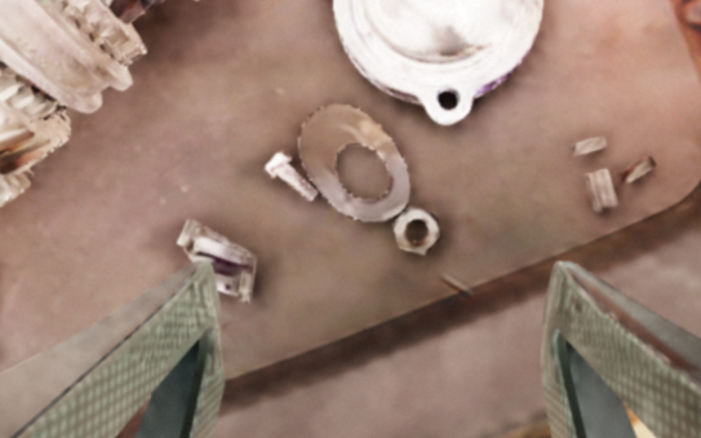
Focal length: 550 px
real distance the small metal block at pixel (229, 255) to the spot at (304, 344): 47 millimeters
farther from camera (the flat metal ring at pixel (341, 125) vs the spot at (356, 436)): the flat metal ring at pixel (341, 125)
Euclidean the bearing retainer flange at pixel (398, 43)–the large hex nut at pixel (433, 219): 67 millimeters
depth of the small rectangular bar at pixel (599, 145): 210 millimeters
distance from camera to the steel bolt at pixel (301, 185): 213 millimeters
